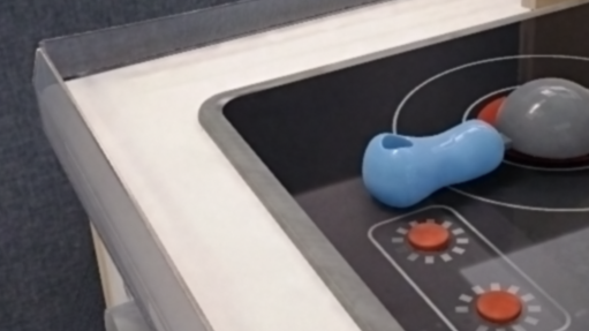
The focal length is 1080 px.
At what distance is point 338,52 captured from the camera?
43.2 centimetres

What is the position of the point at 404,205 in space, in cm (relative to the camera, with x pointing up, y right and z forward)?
(-1.2, 3.2, 32.0)

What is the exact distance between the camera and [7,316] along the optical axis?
0.619 m

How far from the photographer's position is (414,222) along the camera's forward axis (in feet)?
1.047

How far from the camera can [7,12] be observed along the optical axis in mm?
551

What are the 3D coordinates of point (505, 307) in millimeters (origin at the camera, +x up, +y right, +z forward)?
(-37, 55, 280)

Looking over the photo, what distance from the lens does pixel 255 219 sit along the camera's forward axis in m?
0.334

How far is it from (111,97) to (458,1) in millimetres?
157

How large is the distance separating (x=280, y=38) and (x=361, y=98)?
2.82 inches

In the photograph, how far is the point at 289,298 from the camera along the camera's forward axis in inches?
11.79

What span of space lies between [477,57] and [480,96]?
0.032 m

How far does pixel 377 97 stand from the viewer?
1.272 feet

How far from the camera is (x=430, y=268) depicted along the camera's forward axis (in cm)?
30.0

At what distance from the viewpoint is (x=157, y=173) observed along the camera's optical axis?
1.186 ft

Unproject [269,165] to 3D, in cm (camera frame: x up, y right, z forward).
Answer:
(0.0, -0.8, 35.3)
